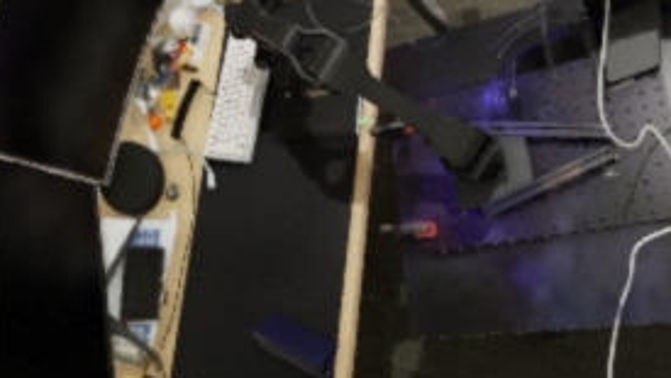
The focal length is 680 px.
Checking: how far is the large monitor at column 32, row 57 from my camera right now? 4.5 ft
The point at column 498, row 174 closer than the white keyboard at column 250, row 93? Yes
What's the distance from my viewpoint to the small black rectangle at column 135, row 276? 5.1 ft
How far does the camera sit from the black desk mat at column 240, row 232? 4.9 ft
Depth estimate for the point at column 611, row 35, please. 4.0 ft
How far does the point at column 240, row 45 lie from the point of view of this shot? 5.1 ft
Find the depth of the point at column 423, row 181. 4.4 ft
